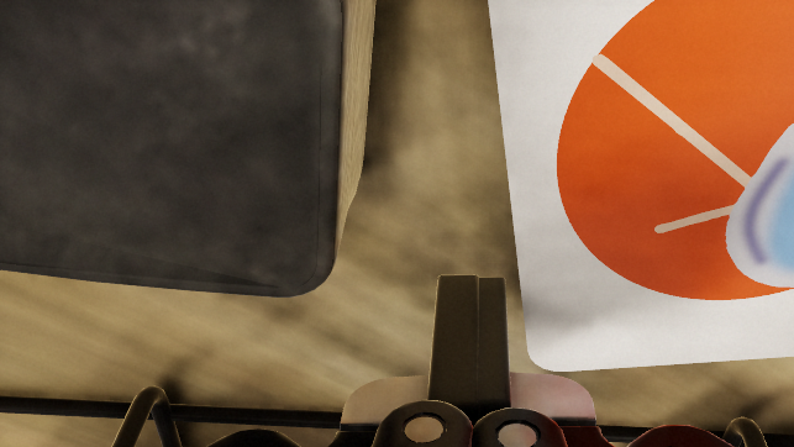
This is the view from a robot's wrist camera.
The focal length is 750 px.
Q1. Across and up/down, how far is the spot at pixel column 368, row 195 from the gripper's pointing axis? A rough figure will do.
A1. It's 2 centimeters left and 2 centimeters up.

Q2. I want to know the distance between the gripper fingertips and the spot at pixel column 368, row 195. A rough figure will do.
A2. Estimated at 3 centimeters.

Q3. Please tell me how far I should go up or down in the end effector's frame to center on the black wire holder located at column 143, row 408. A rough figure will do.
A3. Go 3 centimeters down.

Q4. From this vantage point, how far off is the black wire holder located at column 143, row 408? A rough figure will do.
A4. Close to 16 centimeters.

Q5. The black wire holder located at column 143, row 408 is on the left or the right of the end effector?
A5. Going by the photo, left.

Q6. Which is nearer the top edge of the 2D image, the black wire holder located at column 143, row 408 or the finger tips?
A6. The finger tips are nearer the top of the 2D image than the black wire holder located at column 143, row 408.

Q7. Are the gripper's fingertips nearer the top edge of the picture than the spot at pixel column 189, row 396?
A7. Yes.

